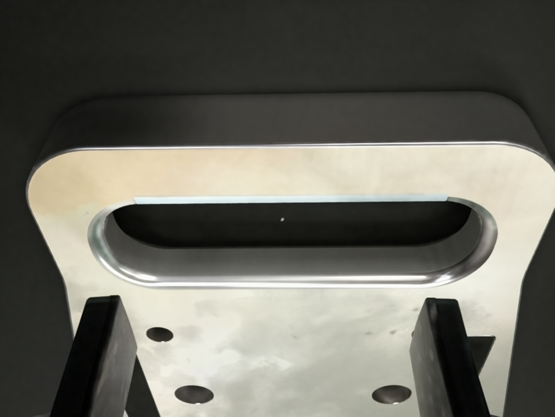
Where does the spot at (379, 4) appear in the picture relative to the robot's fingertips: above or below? The spot at (379, 4) appears above the robot's fingertips in the picture.
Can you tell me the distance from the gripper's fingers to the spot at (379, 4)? It's 7 centimetres.
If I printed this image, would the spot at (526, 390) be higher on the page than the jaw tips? Nope.
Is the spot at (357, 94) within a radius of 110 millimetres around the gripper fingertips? yep
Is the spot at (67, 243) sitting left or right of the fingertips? I'm going with left.
